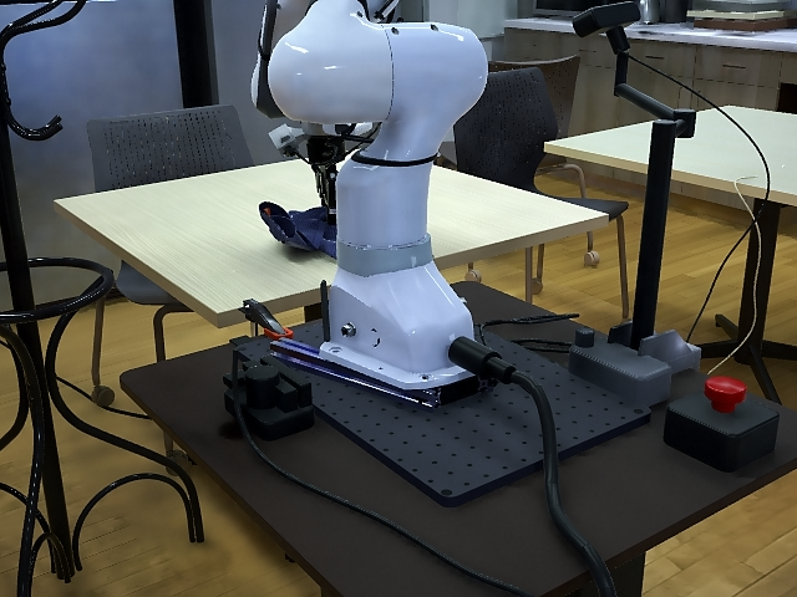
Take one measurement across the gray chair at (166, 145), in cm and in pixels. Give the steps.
Physical size ≈ 42.5 cm
Edges: (92, 155), (244, 136)
Size in the image = √((244 - 92)² + (155 - 136)²) = 153 px
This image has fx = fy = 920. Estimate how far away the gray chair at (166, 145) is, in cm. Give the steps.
Depth = focal length · physical size / size in the image = 920 · 42.5 / 153 = 255.6 cm
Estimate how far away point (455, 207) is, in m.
2.029
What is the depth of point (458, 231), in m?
1.856
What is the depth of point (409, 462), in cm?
94.3
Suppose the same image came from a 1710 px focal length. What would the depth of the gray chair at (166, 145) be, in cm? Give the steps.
Depth = focal length · physical size / size in the image = 1710 · 42.5 / 153 = 475.0 cm
